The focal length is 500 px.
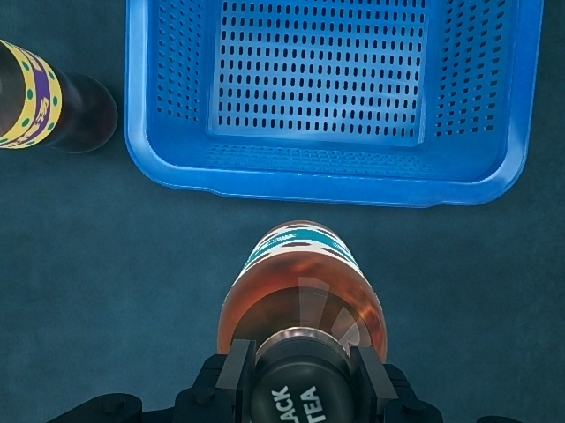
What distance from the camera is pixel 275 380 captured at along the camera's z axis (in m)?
0.135

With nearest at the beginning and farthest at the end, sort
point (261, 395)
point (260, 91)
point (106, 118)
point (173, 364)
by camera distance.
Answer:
1. point (261, 395)
2. point (106, 118)
3. point (260, 91)
4. point (173, 364)

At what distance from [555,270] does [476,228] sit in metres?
0.080

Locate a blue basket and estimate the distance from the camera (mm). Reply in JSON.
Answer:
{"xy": [402, 175], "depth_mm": 345}

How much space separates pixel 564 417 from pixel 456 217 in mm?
209

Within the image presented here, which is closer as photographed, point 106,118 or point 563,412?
point 106,118

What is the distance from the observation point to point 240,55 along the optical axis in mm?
427

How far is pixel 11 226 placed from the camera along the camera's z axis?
450 millimetres

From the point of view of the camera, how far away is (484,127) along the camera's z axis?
0.354m

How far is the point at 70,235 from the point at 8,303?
86mm

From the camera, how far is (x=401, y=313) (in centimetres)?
45.0

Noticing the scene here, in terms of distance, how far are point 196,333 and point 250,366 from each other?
0.335 meters

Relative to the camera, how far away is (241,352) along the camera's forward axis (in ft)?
0.461

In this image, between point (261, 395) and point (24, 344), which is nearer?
point (261, 395)

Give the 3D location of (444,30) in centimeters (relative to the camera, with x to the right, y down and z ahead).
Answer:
(13.2, -14.8, 41.2)

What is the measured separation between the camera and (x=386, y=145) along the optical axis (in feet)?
1.426

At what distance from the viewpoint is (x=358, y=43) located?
0.429 metres

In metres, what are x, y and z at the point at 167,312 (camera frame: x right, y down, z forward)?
(-0.104, 0.091, 0.455)
